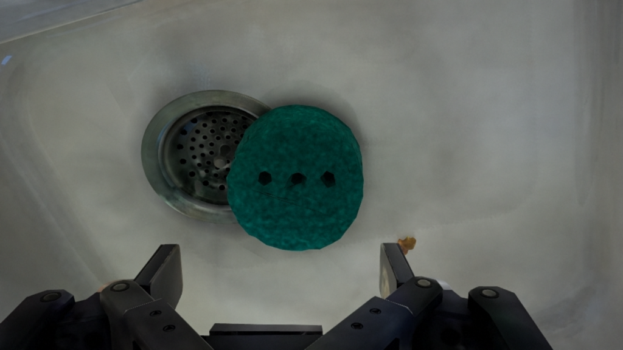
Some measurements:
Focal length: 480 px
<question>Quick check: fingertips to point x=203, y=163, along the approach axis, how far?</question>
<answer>Roughly 17.7 centimetres</answer>
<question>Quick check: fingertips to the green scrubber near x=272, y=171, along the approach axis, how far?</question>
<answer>Roughly 10.6 centimetres</answer>
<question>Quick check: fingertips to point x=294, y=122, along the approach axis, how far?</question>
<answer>Roughly 10.2 centimetres</answer>
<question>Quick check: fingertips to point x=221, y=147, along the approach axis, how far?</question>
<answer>Roughly 17.0 centimetres</answer>
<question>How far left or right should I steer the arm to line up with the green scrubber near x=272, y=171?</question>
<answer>Left: 1.3 centimetres</answer>
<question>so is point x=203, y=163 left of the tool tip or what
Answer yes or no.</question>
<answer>Yes</answer>
